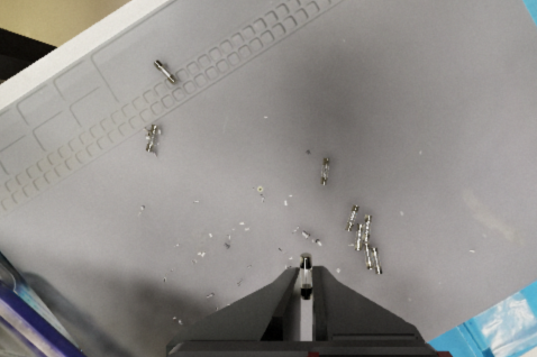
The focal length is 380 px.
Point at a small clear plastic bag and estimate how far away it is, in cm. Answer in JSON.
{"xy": [506, 332], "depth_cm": 28.7}
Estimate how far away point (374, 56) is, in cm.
27.0
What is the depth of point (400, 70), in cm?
27.2
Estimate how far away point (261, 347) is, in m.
0.083
